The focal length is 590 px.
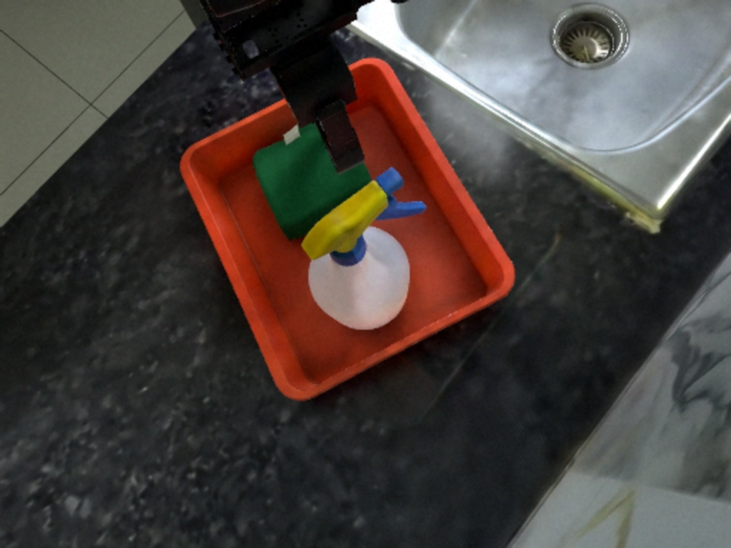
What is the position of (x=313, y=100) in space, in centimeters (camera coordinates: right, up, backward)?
(-4.0, 13.3, -44.9)

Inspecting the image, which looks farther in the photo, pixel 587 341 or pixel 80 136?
pixel 80 136

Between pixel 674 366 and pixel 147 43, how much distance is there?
1.70 m

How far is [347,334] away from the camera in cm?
59.9

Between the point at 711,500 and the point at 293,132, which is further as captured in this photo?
the point at 293,132

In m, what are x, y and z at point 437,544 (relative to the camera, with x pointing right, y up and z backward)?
(0.066, -0.249, -0.539)

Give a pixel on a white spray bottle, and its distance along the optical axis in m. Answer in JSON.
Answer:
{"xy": [379, 293], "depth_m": 0.532}

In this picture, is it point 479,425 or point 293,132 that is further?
point 293,132

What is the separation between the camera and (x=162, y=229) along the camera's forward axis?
65.9 cm

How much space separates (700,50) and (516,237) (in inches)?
19.16

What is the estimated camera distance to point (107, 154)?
0.69 meters

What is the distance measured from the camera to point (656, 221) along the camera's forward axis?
598mm

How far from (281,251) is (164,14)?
142.0 cm

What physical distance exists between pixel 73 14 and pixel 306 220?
1.60 metres

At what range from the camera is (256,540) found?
558mm

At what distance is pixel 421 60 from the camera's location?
0.68 metres

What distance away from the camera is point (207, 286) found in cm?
63.4

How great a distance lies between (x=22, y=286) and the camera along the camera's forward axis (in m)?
0.66
